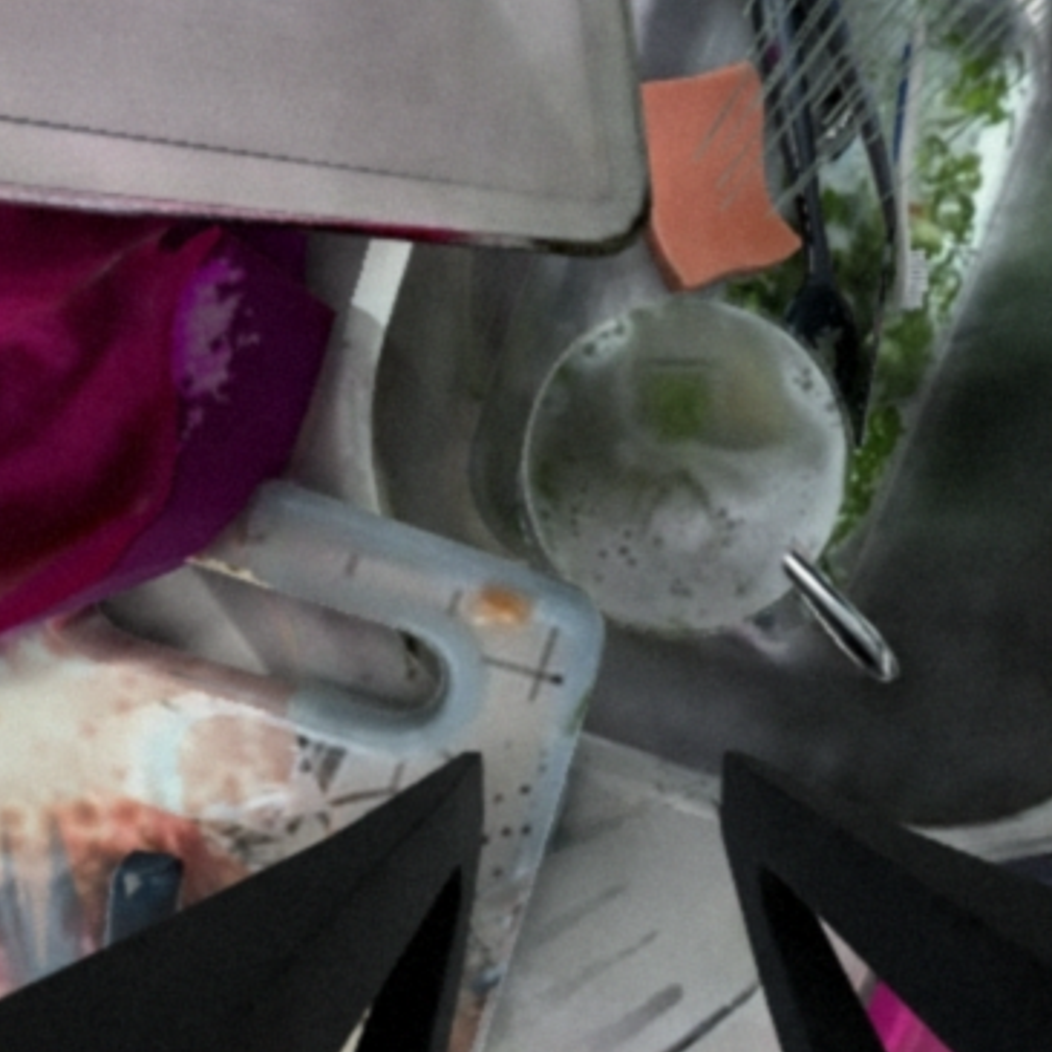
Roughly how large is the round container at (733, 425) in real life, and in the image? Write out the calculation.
Physical span: about 17.7 cm
Opposite edges: (688, 291), (688, 633)
Span in the image = 633 - 291 = 342 px
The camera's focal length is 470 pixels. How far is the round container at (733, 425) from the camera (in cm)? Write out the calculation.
Distance = focal length * physical span / span in the image = 470 * 17.7 / 342 = 24.3 cm
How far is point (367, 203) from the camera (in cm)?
8.5
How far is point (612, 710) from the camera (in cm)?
17.1
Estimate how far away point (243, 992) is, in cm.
2.3
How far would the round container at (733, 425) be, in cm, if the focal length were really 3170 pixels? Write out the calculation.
Distance = focal length * physical span / span in the image = 3170 * 17.7 / 342 = 164.1 cm
